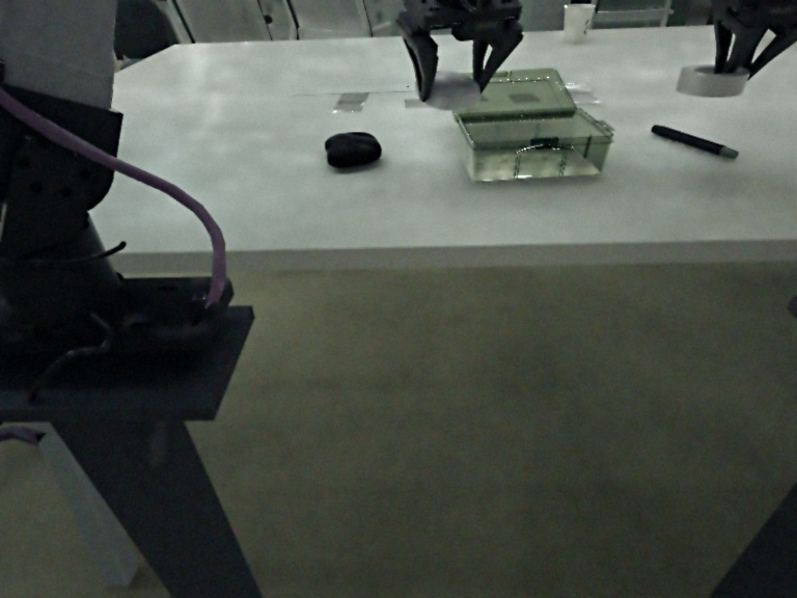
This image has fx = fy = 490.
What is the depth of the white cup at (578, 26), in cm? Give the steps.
Real size ≈ 10.3 cm
Edge pixels: (578, 43), (580, 4)
Apparent size = √((580 − 578)² + (43 − 4)²) = 39 px
Distance from the camera = focal length × real size ÷ apparent size = 490 × 10.3 ÷ 39 = 129.4 cm
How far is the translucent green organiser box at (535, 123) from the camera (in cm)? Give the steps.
Real size ≈ 17.0 cm
Edge pixels: (458, 129), (596, 120)
Apparent size = √((596 − 458)² + (129 − 120)²) = 138 px
Distance from the camera = focal length × real size ÷ apparent size = 490 × 17.0 ÷ 138 = 60.4 cm
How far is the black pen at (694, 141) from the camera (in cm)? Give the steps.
Real size ≈ 10.2 cm
Edge pixels: (651, 127), (721, 150)
Apparent size = √((721 − 651)² + (150 − 127)²) = 74 px
Distance from the camera = focal length × real size ÷ apparent size = 490 × 10.2 ÷ 74 = 67.5 cm
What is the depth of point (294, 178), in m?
0.618
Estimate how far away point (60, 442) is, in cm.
78.3
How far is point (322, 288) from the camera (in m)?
1.731
